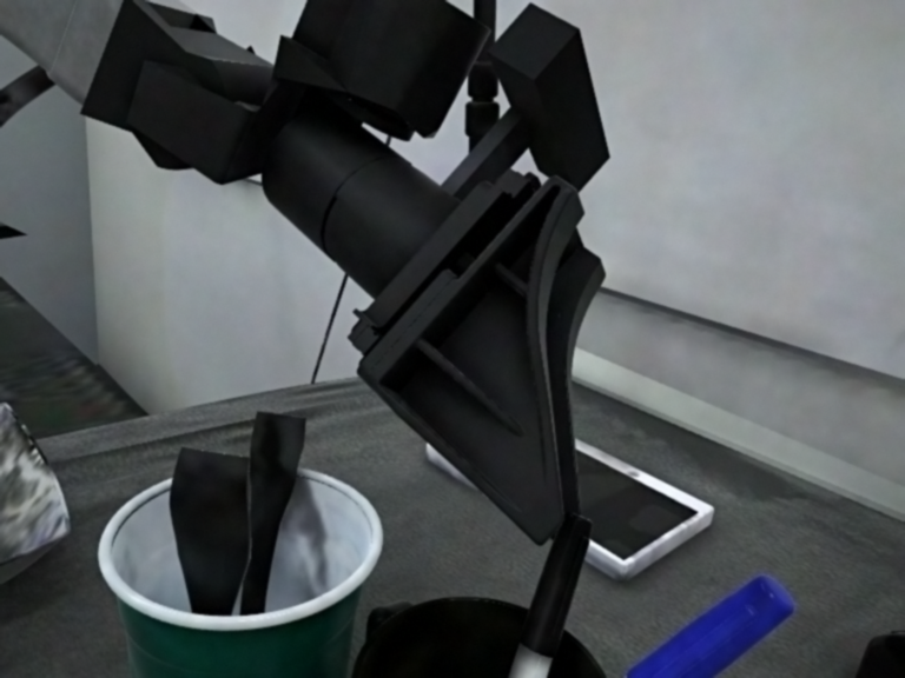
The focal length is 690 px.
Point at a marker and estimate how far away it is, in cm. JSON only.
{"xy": [566, 575], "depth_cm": 23.4}
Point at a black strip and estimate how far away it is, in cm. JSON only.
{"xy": [204, 502], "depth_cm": 21.4}
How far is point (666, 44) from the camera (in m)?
0.656
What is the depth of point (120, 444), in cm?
53.6
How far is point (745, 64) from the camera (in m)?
0.605
